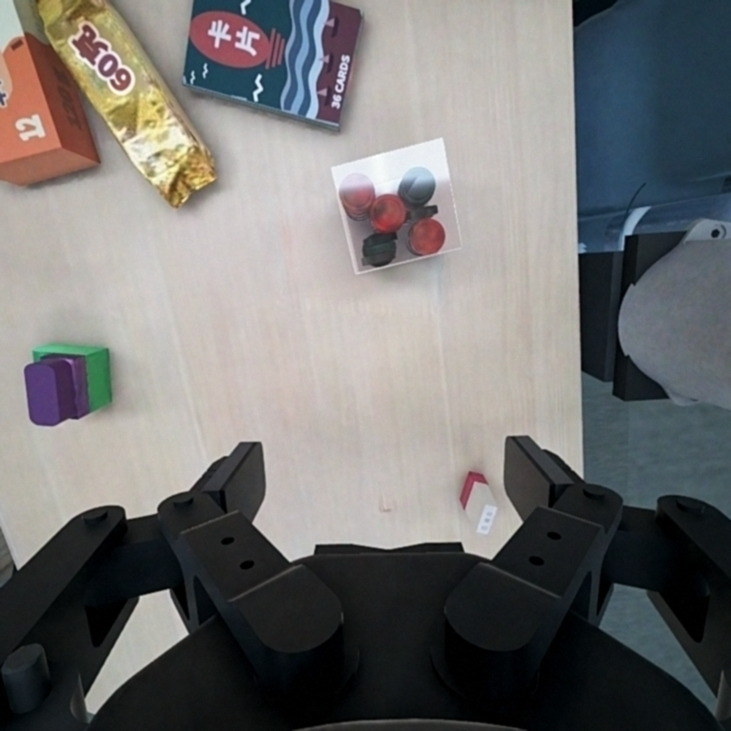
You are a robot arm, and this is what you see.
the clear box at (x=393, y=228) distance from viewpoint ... 31.2 cm
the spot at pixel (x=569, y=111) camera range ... 39.6 cm
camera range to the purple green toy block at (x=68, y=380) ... 39.4 cm
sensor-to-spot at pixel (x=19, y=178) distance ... 39.4 cm
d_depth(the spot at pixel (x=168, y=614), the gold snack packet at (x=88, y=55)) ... 18.5 cm
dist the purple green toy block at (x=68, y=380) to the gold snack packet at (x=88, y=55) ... 28.1 cm
